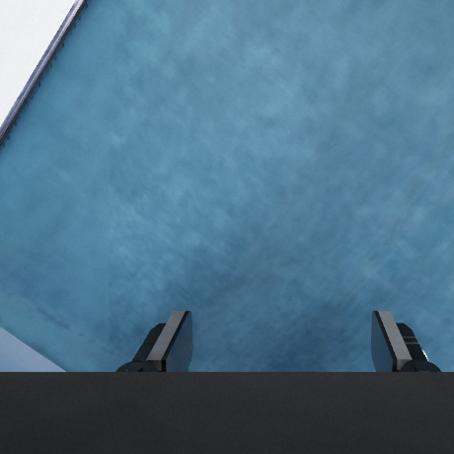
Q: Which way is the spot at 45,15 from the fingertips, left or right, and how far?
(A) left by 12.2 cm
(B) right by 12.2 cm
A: A
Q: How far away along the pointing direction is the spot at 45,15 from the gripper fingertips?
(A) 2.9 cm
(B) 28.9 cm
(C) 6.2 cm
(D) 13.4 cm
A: C
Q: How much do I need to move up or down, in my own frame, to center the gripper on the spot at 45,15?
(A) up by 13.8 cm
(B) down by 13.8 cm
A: A
